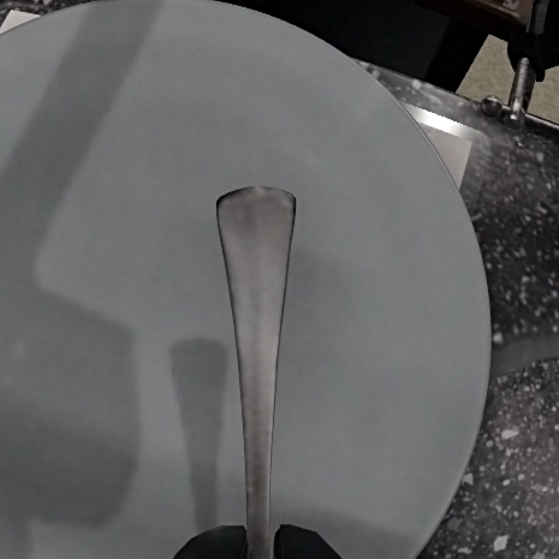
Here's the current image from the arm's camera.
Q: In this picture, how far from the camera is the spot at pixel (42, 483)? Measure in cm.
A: 19.7
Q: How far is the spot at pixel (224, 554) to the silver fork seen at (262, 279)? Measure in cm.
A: 6.9
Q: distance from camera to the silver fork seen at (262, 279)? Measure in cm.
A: 15.4
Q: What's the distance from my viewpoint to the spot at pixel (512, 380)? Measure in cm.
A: 21.5
